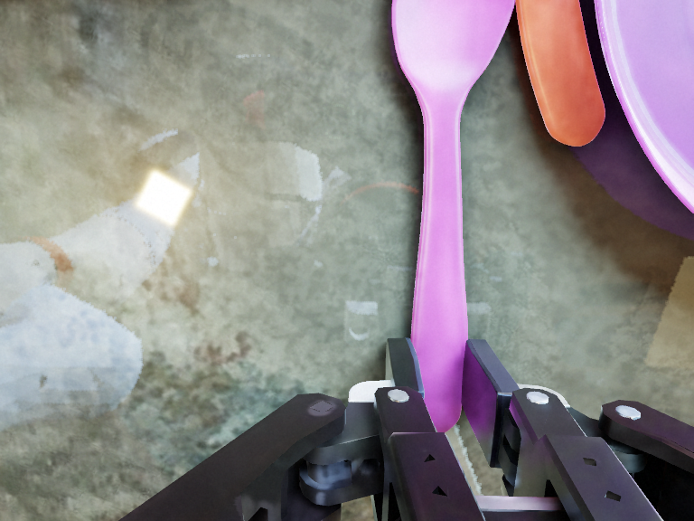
The orange-red knife seen at (555, 84) appears at a camera distance of 13.9 centimetres.
From the viewpoint of this photo, the purple spoon seen at (468, 29) is 13.8 centimetres away.
Of the point at (578, 517) and the point at (370, 387), the more remote from the camera is the point at (370, 387).
When the point at (456, 452) and the point at (185, 51) are compared by camera distance, the farther is the point at (456, 452).
The distance separating the purple spoon seen at (468, 29) and the orange-red knife seen at (555, 84) is roughly 2.8 centimetres.
The point at (628, 220) appears at a camera distance of 15.6 centimetres.
The z-distance from the camera to the point at (406, 230) is 15.6 centimetres.
